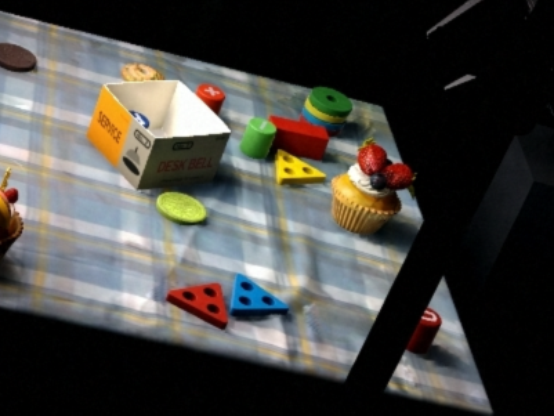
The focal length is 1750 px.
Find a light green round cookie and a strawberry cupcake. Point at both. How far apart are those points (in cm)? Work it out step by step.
Light green round cookie: pixel (178, 209), depth ≈ 151.7 cm
Strawberry cupcake: pixel (369, 194), depth ≈ 157.6 cm
Offset across the image ≈ 16.9 cm
Depth offset = 157.6 − 151.7 = 5.9 cm
Straight-line distance = √(offset across the image² + depth offset²) = √(16.9² + 5.9²) = 17.9 cm
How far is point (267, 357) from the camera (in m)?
1.382
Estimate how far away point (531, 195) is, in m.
1.835
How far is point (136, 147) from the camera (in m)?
1.525
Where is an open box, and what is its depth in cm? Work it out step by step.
Pixel: (159, 152)
Edge pixels: (90, 139), (227, 128)
Size in pixels = √((227 − 90)² + (139 − 128)²) = 137 px
Real size ≈ 12.4 cm
Depth = focal length × real size / size in pixels = 1750 × 12.4 / 137 = 158.4 cm
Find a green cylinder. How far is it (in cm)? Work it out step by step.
Pixel: (249, 145)
Edge pixels: (250, 157), (265, 120)
Size in pixels = √((265 − 250)² + (157 − 120)²) = 40 px
Real size ≈ 3.8 cm
Depth = focal length × real size / size in pixels = 1750 × 3.8 / 40 = 166.2 cm
